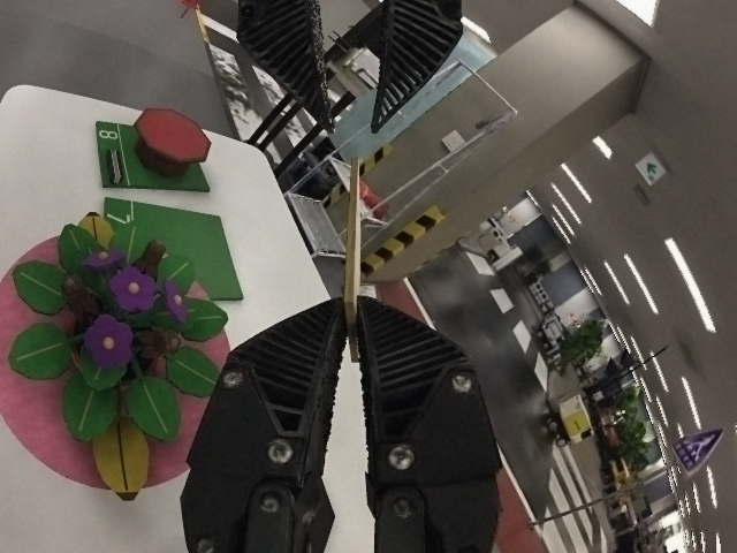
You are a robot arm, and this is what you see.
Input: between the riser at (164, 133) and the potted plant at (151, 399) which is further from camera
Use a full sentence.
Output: Of the riser at (164, 133) and the potted plant at (151, 399), the one with the larger depth is the riser.
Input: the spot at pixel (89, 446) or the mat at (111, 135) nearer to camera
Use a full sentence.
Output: In this photo, of the spot at pixel (89, 446) and the mat at (111, 135), the one closer to the camera is the spot at pixel (89, 446).
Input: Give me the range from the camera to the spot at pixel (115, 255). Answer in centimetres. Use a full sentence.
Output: Judging by eye, the spot at pixel (115, 255) is 14.3 cm from the camera.
